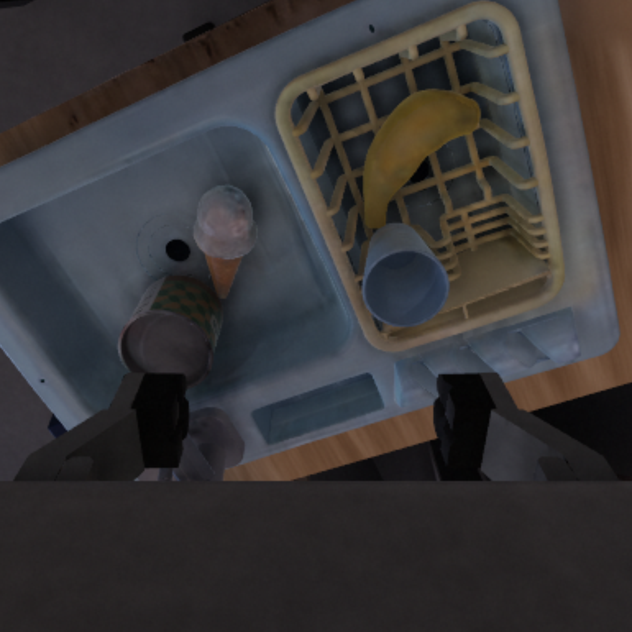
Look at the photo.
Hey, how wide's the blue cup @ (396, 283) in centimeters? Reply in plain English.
In reality, the blue cup @ (396, 283) is 5 cm wide.
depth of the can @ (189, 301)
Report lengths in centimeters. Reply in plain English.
Along the camera's viewing axis, the can @ (189, 301) is 40 cm out.
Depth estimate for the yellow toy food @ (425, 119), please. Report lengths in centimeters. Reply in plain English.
From where the picture was taken, the yellow toy food @ (425, 119) is about 33 cm away.
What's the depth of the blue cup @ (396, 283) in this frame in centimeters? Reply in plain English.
Relative to the camera, the blue cup @ (396, 283) sits at a depth of 38 cm.
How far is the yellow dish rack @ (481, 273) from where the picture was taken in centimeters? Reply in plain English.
In this image, the depth of the yellow dish rack @ (481, 273) is roughly 38 cm.
